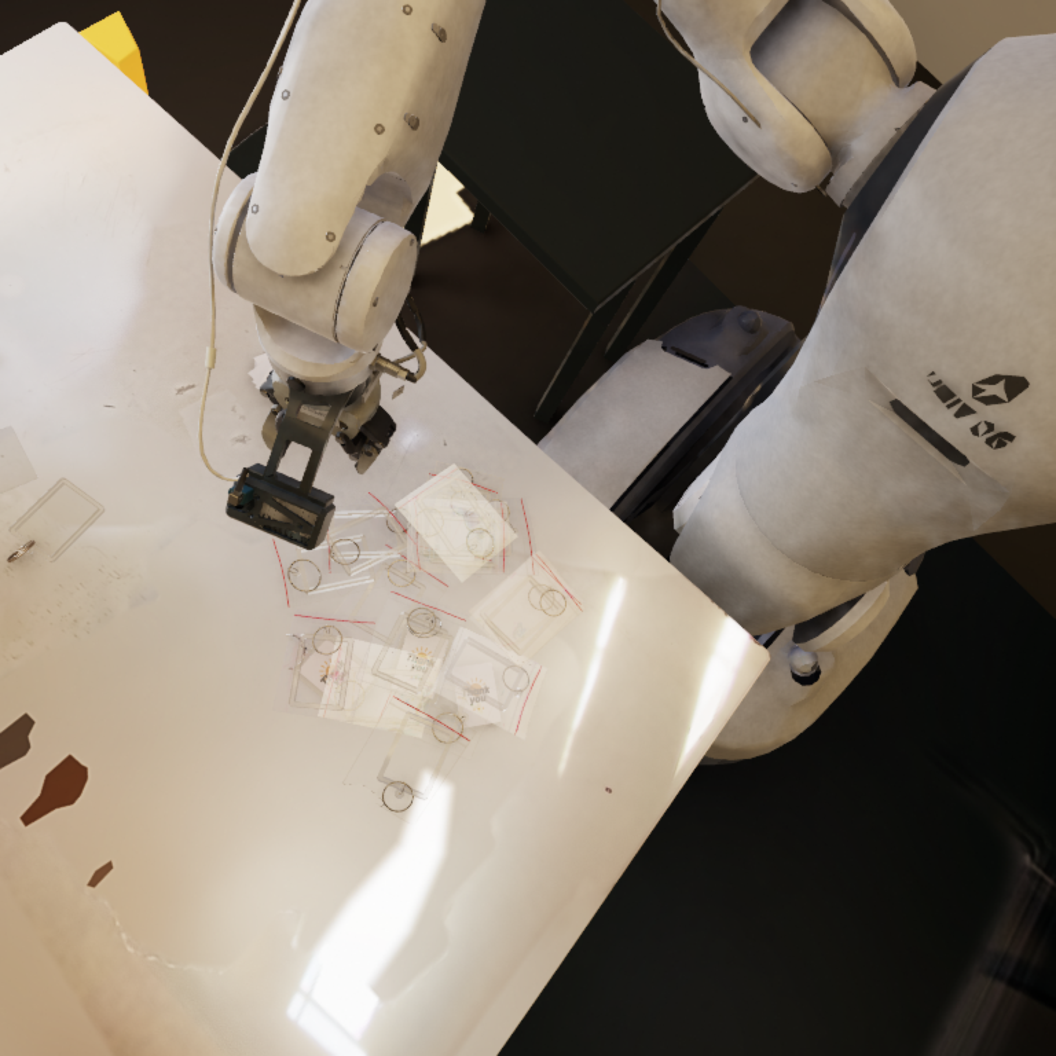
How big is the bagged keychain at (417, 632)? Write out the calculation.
Real span: about 8.2 cm
Edges: (398, 687), (429, 600)
Apparent span = sqrt((429 - 398)^2 + (687 - 600)^2) = 92 px
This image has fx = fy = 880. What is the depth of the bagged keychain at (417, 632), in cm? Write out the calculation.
Distance = focal length * real span / apparent span = 880 * 8.2 / 92 = 78.4 cm
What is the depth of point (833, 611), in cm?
102.2
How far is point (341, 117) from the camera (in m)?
0.46
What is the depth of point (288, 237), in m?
0.47
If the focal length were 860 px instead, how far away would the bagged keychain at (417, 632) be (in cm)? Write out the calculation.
Distance = focal length * real span / apparent span = 860 * 8.2 / 92 = 76.7 cm
